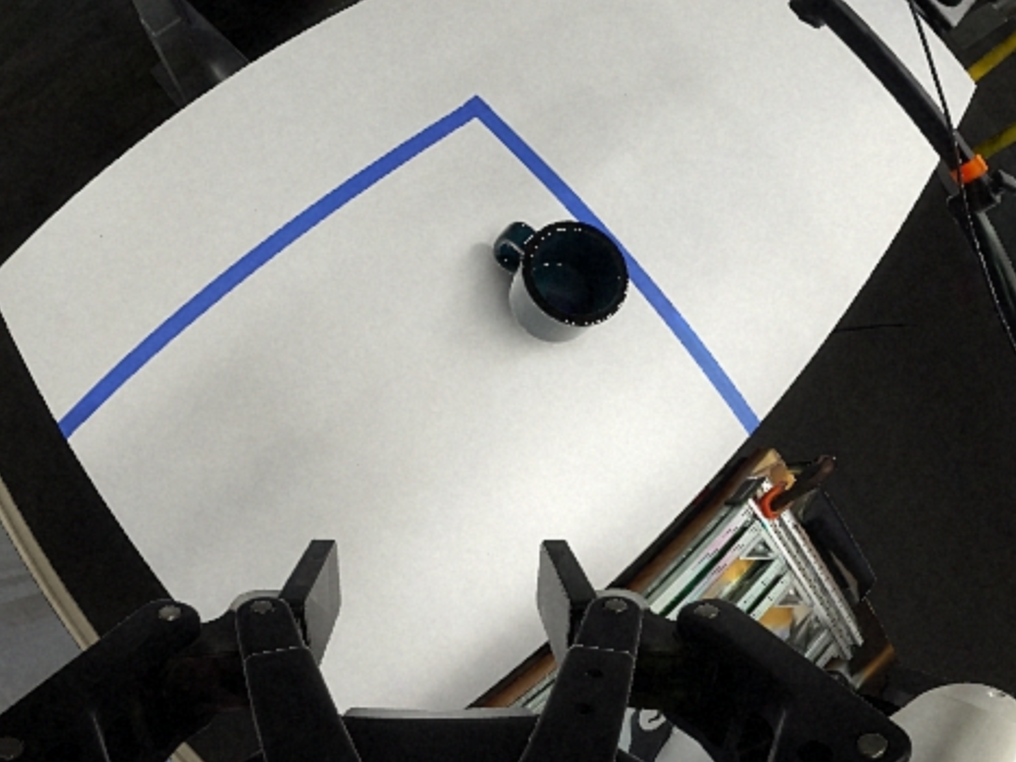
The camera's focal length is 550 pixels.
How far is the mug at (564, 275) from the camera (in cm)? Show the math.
Physical size ~ 10.7 cm
Edges: (547, 224), (584, 332)
Size in the image = sqrt((584 - 547)**2 + (332 - 224)**2) = 114 px
Depth = focal length * physical size / size in the image = 550 * 10.7 / 114 = 51.6 cm
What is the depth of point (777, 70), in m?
0.671
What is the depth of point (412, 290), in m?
0.577
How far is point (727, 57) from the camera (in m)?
0.665
